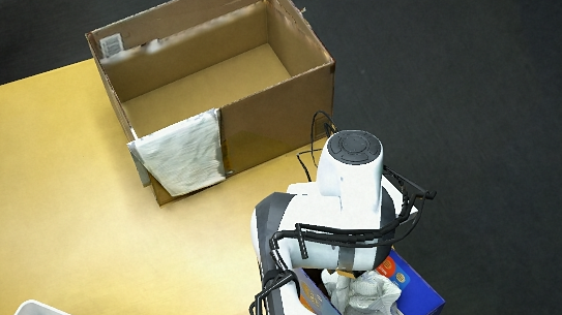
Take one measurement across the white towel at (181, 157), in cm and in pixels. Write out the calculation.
True size ≈ 19.3 cm
Endpoints: (138, 174), (220, 143)
Size in the image = √((220 − 138)² + (174 − 143)²) = 88 px
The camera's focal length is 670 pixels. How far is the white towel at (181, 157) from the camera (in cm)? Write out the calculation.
Depth = focal length × true size ÷ size in the image = 670 × 19.3 ÷ 88 = 146.9 cm
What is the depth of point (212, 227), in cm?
155.7
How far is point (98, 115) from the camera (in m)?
1.768
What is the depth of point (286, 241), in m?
0.826
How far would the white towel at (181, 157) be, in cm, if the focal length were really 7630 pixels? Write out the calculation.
Depth = focal length × true size ÷ size in the image = 7630 × 19.3 ÷ 88 = 1673.4 cm
